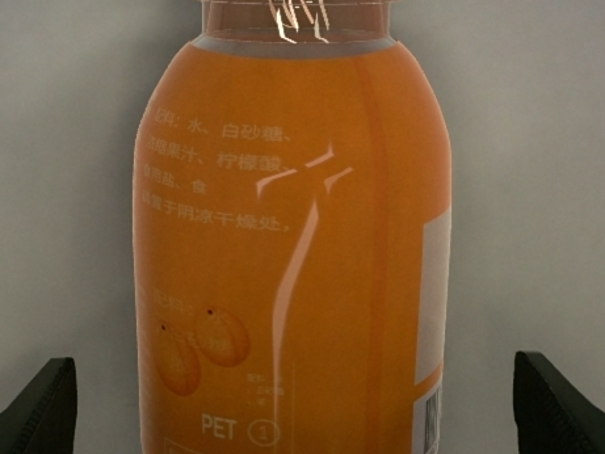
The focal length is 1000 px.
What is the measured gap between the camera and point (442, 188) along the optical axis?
0.610 feet

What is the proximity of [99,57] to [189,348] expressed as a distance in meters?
0.07

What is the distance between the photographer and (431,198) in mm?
182

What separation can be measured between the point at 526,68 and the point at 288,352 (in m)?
0.09

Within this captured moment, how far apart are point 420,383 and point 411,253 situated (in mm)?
28

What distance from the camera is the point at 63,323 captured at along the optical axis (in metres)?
0.25

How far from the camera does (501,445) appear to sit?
273 millimetres

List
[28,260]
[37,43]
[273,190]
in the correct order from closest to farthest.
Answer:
[273,190] → [37,43] → [28,260]

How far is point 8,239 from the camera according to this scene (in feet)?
0.78

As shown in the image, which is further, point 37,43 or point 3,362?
point 3,362

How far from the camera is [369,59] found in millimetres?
175

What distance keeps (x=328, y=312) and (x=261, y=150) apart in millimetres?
31

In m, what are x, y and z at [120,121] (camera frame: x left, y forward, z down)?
(0.041, 0.225, -0.024)

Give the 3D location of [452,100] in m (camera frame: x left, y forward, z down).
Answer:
(-0.033, 0.226, -0.028)

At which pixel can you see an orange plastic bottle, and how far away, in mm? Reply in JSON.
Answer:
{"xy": [292, 192], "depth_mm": 168}

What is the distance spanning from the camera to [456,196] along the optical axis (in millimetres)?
237

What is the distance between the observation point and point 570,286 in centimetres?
25.0

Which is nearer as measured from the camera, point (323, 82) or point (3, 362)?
point (323, 82)
